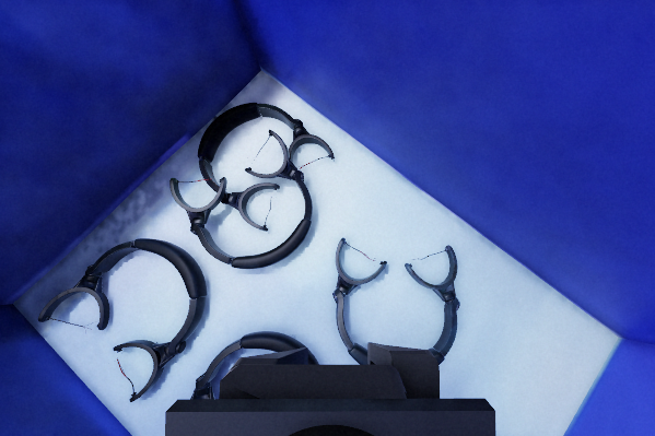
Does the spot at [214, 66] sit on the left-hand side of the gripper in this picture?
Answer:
yep
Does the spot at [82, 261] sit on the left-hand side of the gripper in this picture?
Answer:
yep
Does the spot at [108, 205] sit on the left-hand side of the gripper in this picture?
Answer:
yep
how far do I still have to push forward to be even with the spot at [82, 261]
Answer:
7.1 inches
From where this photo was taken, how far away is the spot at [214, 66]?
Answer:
14.1 inches
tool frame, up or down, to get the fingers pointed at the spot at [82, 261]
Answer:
up
